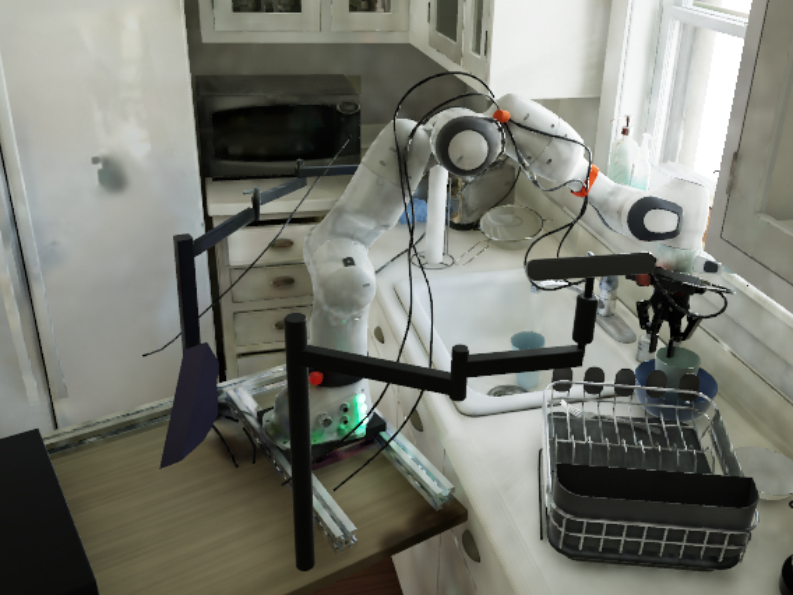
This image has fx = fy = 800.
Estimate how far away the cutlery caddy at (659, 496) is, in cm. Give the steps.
True size ≈ 31.9 cm
Edges: (552, 489), (756, 504)
Apparent size = √((756 - 552)² + (504 - 489)²) = 205 px
Distance = focal length · true size / apparent size = 800 · 31.9 / 205 = 124.5 cm
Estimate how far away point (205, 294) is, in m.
2.548
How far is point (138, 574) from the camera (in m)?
1.306
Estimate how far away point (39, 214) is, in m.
2.296
